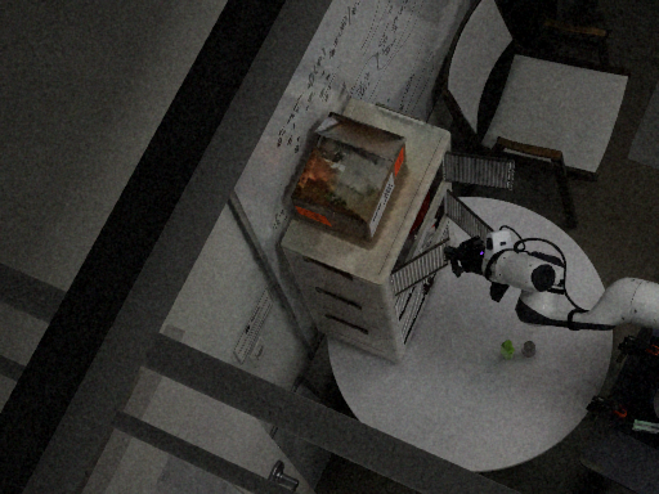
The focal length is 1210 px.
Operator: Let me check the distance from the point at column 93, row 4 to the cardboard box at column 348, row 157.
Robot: About 1.29 metres
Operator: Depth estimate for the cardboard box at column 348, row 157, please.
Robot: About 3.10 metres
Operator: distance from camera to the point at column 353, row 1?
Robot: About 3.06 metres
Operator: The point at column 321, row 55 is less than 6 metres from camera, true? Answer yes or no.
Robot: Yes
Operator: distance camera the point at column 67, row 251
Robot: About 2.13 metres
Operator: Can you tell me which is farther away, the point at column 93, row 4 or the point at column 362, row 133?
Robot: The point at column 362, row 133
